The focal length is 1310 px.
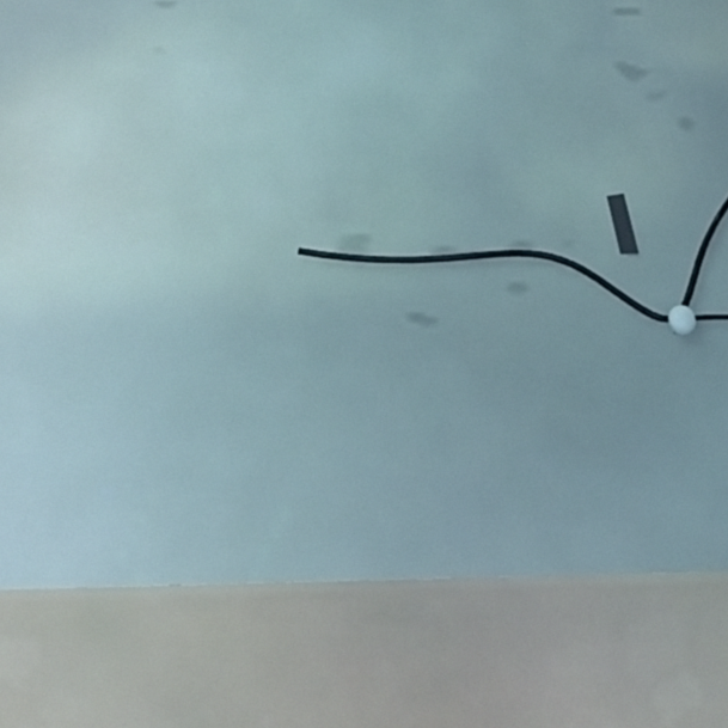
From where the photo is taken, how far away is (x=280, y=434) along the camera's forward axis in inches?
53.87

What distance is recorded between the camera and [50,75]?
156.1cm

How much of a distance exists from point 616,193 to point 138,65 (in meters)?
0.590

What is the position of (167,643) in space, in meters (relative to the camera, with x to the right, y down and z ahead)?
(-0.061, 0.087, 0.409)

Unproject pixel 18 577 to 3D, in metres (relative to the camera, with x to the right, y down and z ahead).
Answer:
(-0.341, 0.211, 1.293)

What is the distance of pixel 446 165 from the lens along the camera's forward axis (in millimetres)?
1522

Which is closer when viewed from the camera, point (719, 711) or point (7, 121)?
point (719, 711)

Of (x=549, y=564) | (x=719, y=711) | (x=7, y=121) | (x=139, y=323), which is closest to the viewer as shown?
(x=719, y=711)

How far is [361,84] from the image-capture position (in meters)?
1.570

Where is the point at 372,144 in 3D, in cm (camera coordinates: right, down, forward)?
(1.0, -25.8, 153.2)

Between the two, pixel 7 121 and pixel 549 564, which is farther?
pixel 7 121

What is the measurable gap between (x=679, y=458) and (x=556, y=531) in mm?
157

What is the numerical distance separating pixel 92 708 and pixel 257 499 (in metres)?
0.938

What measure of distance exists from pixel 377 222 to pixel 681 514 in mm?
464

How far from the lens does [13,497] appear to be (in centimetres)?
132.9

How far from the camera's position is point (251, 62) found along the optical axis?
1.579 m

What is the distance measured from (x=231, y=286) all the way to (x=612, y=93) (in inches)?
20.58

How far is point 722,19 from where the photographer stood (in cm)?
163.0

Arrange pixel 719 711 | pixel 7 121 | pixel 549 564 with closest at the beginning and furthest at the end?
pixel 719 711
pixel 549 564
pixel 7 121

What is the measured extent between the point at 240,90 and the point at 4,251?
34.1 cm

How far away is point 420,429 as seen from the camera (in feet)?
4.512

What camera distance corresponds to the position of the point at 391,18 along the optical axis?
5.299 ft

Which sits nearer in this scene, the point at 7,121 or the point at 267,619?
the point at 267,619
